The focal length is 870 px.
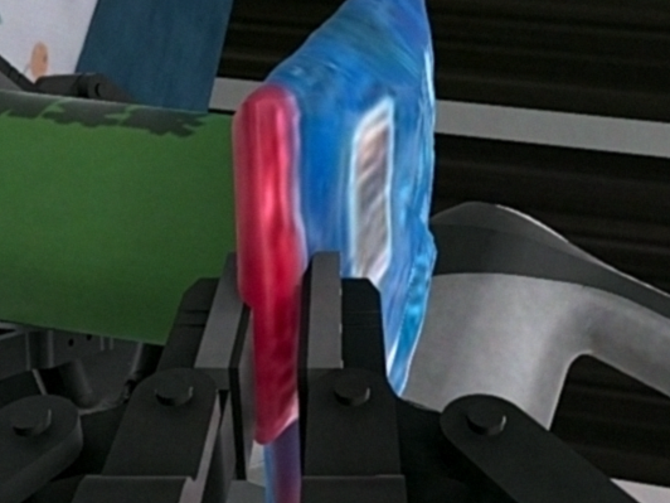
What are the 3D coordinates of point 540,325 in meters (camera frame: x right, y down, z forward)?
(0.095, 0.034, 0.404)

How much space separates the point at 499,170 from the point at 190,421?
1221mm

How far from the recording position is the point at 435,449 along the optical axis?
12.1cm

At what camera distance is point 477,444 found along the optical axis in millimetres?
114

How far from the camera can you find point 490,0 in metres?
1.13

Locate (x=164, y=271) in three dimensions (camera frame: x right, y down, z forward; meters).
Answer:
(-0.041, 0.005, 0.212)

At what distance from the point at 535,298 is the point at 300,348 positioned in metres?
0.29

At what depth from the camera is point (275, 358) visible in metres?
0.15

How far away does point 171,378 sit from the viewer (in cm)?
12.4

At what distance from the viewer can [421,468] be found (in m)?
0.12

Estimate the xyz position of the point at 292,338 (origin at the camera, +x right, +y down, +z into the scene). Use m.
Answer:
(-0.007, 0.015, 0.152)

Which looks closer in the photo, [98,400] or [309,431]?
[309,431]

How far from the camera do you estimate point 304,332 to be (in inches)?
5.42

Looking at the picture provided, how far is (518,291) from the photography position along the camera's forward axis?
40.4 centimetres

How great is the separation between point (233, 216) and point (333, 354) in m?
0.08

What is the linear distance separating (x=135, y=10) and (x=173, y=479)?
51.4 cm

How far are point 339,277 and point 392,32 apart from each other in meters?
0.09

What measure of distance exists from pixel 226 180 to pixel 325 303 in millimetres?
75

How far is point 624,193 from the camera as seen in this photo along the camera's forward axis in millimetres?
1274
